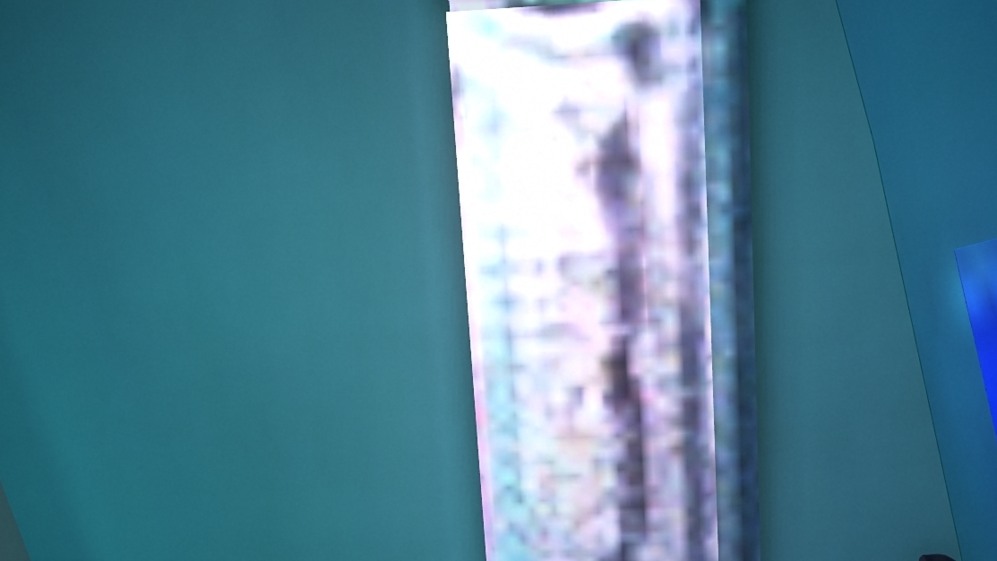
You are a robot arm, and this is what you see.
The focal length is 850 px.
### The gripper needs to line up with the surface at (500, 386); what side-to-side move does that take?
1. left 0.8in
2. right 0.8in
1

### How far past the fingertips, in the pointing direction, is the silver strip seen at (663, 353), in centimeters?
1.5cm

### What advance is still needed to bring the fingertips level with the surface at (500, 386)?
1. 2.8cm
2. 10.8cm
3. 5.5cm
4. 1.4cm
4

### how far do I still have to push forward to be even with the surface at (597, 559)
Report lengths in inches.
0.3in

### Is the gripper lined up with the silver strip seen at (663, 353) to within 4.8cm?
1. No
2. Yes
2

